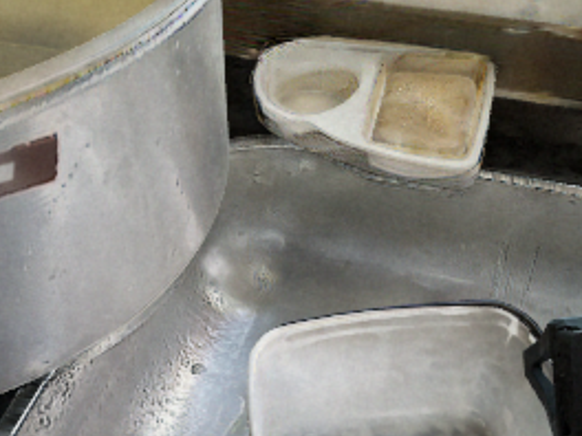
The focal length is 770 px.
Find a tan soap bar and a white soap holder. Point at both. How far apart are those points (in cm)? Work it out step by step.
Tan soap bar: at (419, 97), depth ≈ 57.3 cm
White soap holder: at (331, 75), depth ≈ 60.2 cm
Offset across the image ≈ 6.8 cm
Depth offset = 60.2 − 57.3 = 2.9 cm
Straight-line distance = √(offset across the image² + depth offset²) = √(6.8² + 2.9²) = 7.4 cm
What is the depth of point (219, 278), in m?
0.599
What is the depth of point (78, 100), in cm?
29.6
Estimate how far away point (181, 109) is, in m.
0.366
